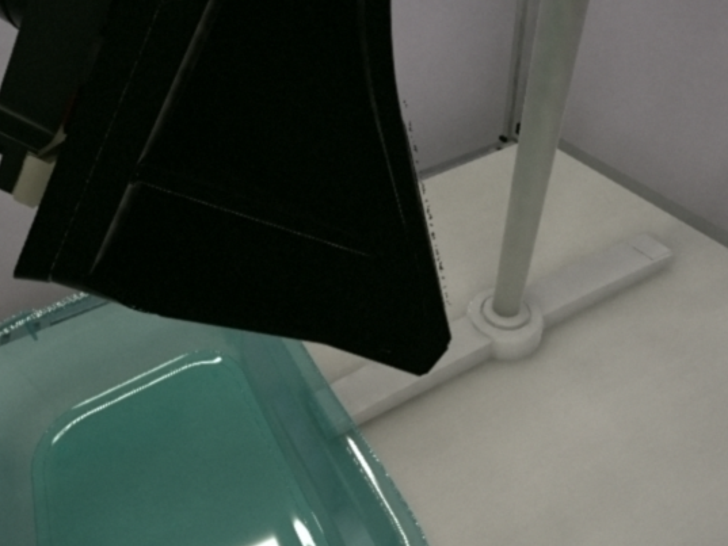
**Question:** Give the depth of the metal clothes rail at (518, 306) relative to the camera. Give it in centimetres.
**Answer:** 42.6 cm

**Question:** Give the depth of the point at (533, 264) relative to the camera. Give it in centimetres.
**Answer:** 51.9 cm

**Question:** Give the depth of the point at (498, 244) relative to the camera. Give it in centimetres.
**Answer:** 54.4 cm

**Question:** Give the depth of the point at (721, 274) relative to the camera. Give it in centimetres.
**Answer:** 49.3 cm

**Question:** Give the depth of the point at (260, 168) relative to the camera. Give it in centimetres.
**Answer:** 9.2 cm

